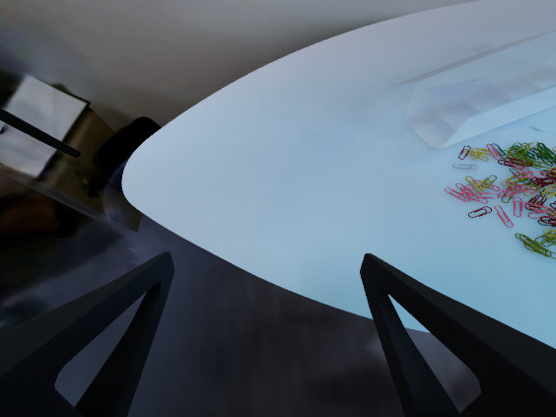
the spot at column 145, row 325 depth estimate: 8.9 cm.
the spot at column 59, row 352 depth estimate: 5.2 cm.
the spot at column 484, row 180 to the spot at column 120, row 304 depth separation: 21.0 cm.
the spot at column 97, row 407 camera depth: 7.4 cm.
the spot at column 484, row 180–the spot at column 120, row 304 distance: 37.9 cm.
